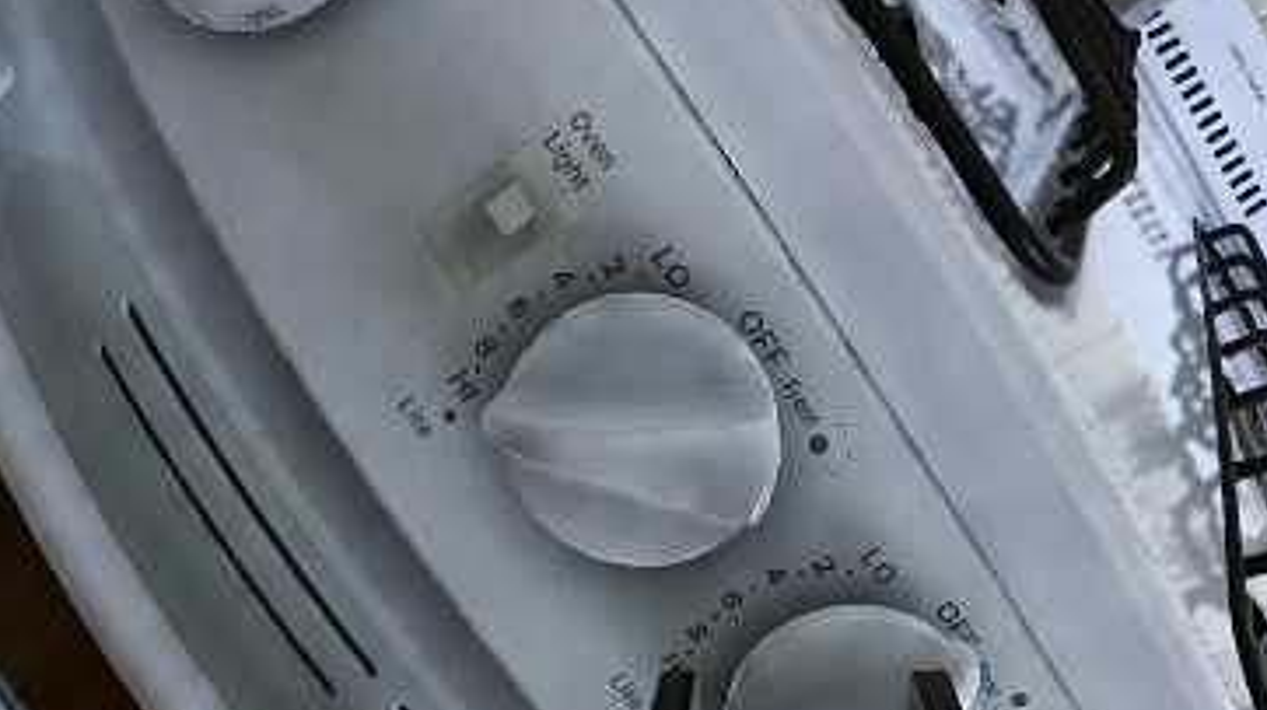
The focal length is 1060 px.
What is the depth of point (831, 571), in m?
0.207
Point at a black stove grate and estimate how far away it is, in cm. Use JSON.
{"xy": [1107, 96], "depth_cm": 24.5}
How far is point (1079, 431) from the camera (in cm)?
20.5
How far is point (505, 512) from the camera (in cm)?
20.4
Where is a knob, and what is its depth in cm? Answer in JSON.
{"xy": [617, 414], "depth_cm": 17.6}
